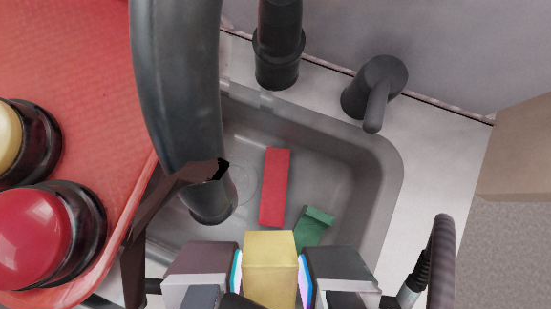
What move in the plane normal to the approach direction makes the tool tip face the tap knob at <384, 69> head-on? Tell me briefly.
Roughly 0.085 meters to the right and 0.106 meters up.

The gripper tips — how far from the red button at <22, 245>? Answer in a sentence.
I estimate 0.166 meters.

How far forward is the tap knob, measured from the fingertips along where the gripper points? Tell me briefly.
0.065 meters in the pointing direction.

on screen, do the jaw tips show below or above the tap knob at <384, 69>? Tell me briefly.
In the shot, the jaw tips are below the tap knob at <384, 69>.

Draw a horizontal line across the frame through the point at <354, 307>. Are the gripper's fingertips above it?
Yes.

